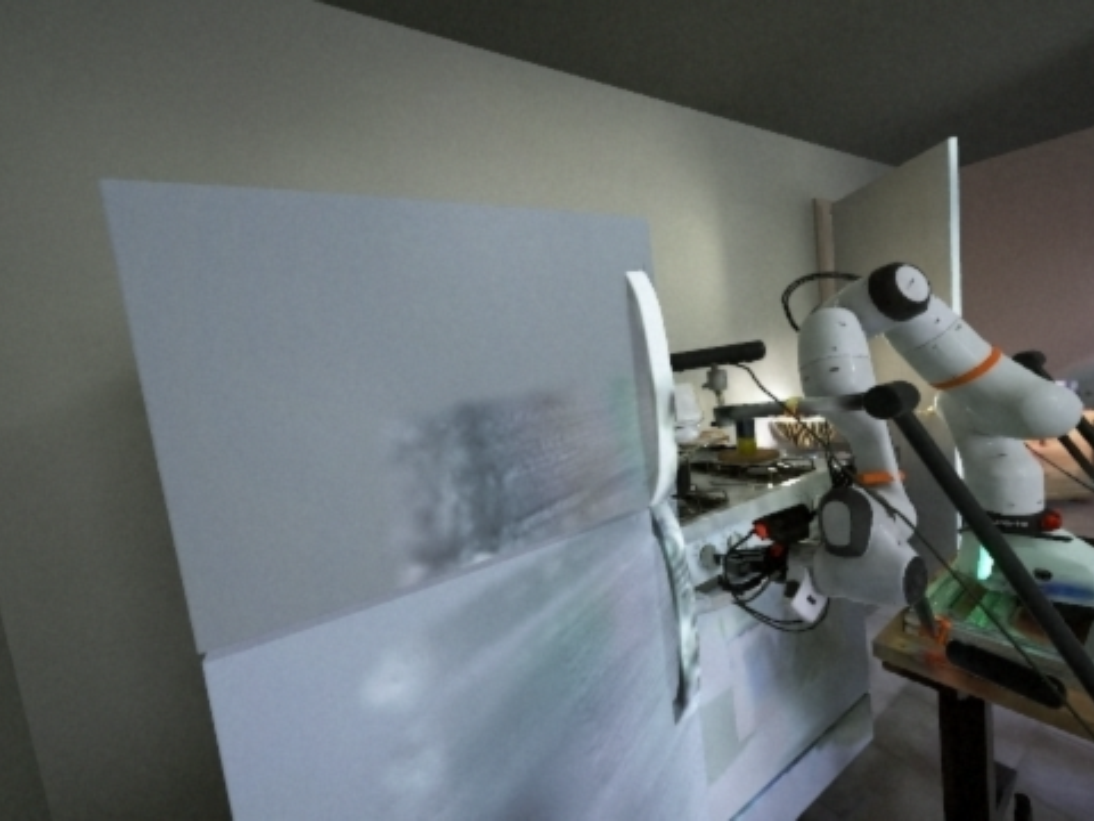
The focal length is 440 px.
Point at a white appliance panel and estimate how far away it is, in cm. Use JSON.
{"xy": [536, 404], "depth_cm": 65.9}
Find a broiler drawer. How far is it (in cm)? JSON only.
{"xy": [833, 742], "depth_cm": 122.3}
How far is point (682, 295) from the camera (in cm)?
202.9
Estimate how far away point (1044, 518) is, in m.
0.79
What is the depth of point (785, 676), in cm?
110.5
